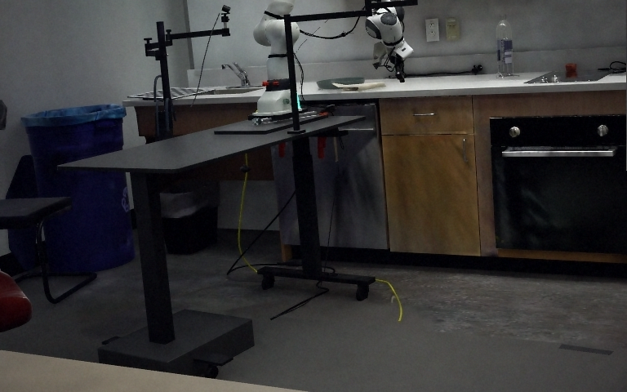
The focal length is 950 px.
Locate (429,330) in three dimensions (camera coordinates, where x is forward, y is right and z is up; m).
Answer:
(3.725, 0.456, -0.527)

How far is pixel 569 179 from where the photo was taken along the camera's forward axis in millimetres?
4062

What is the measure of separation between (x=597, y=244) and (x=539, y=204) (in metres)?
0.297

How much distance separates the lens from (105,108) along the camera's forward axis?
529.3cm

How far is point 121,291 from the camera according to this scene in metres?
4.649

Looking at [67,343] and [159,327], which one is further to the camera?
[67,343]

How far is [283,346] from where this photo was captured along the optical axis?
12.113 ft

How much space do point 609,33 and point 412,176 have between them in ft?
3.773

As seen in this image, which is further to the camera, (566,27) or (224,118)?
(224,118)

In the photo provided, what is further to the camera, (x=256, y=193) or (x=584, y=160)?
(x=256, y=193)

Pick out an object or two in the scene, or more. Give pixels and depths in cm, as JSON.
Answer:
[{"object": "black chair", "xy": [20, 208], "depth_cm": 451.5}, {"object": "wooden drawer", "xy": [436, 120], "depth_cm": 431.8}, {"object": "cupboard door", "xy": [424, 212], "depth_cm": 444.7}]

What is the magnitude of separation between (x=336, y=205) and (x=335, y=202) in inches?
0.66

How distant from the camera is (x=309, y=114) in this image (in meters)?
4.084

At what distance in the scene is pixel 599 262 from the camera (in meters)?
4.184

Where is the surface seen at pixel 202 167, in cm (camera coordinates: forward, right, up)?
(524.4, -61.5, 15.6)

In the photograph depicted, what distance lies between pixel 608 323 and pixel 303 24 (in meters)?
2.456

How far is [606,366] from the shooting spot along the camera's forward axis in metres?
3.229

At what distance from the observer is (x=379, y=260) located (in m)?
4.710
